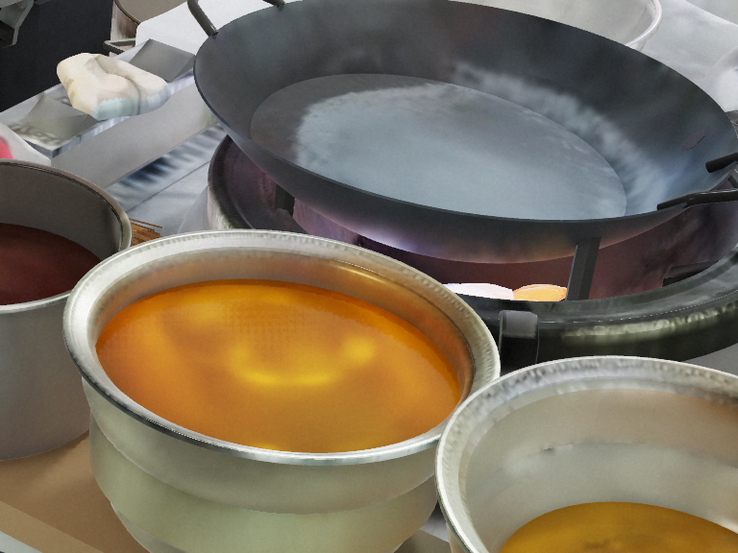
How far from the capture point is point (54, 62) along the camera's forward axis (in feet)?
6.714

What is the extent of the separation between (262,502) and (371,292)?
8.76 inches

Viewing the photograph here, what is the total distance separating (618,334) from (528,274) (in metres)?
0.355

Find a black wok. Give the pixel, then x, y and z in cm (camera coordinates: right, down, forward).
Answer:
(373,98), at (0.4, -15.4, 157.2)

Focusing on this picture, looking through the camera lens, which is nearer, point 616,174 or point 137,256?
point 137,256

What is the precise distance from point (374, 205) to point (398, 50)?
0.379 meters

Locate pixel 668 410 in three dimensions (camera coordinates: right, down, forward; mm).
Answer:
(181, 81, 1103)

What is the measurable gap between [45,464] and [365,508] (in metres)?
0.250

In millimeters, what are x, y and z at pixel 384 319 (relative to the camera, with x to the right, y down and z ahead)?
(10, 28, 1180)

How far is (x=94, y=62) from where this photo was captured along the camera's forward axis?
163.8 cm

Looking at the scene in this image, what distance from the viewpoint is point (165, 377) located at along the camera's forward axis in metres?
1.080

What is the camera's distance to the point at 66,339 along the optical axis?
41.38 inches

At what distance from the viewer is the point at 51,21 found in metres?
2.012

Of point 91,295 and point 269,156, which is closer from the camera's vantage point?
point 91,295

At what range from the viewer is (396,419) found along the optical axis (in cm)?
107.8

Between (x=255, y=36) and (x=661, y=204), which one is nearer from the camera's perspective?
(x=661, y=204)

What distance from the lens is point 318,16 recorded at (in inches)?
63.24

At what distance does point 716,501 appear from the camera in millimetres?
1103

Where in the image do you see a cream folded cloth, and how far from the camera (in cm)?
(110, 94), 159.7 cm
